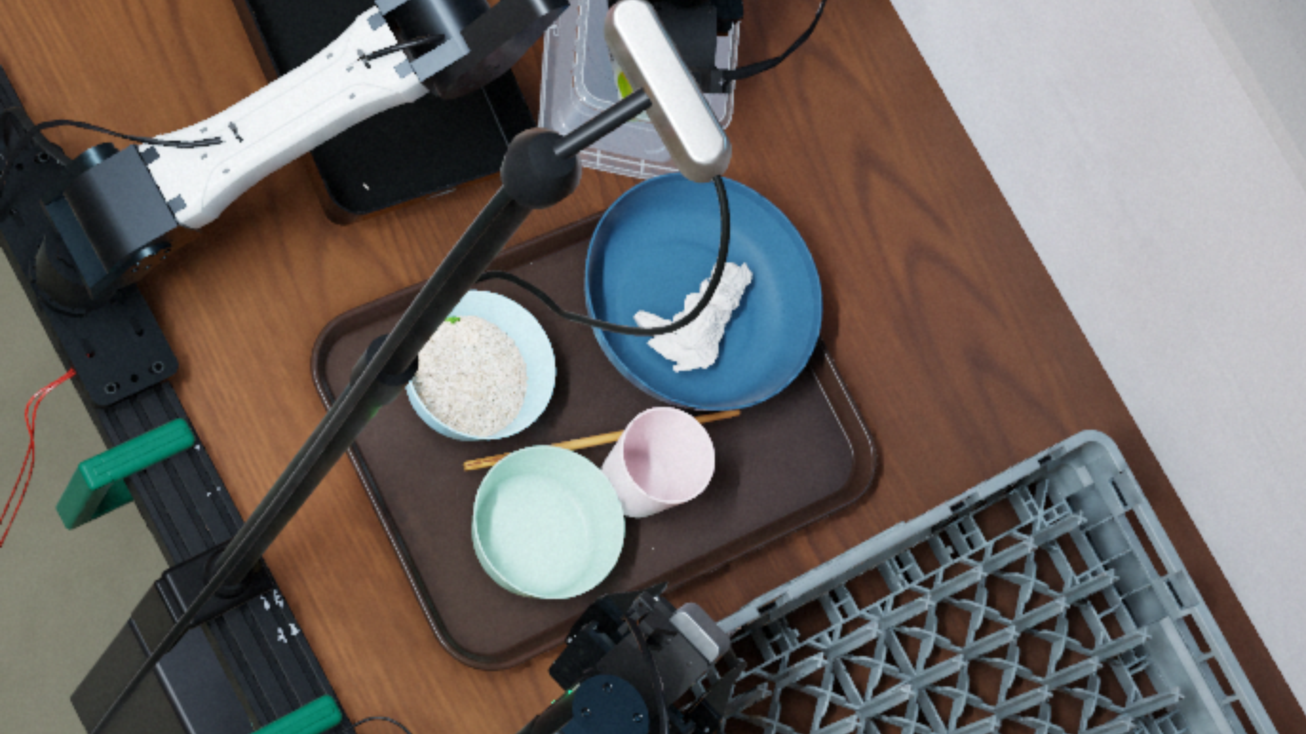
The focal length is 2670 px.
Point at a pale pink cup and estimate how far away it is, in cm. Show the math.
Pixel: (645, 480)
Edges: (612, 484), (706, 435)
Span in pixels = √((706 − 612)² + (484 − 435)²) = 106 px
Physical span ≈ 8.2 cm
Distance = focal length × physical span / span in pixels = 2670 × 8.2 / 106 = 206.5 cm
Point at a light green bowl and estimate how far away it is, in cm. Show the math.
Pixel: (556, 533)
Edges: (547, 447), (547, 598)
Span in pixels = 598 − 447 = 151 px
Physical span ≈ 11.6 cm
Distance = focal length × physical span / span in pixels = 2670 × 11.6 / 151 = 205.1 cm
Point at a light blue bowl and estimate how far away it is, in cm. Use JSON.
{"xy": [521, 328], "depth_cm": 207.9}
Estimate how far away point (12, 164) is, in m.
1.897
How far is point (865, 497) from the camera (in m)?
2.179
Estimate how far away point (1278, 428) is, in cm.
214.4
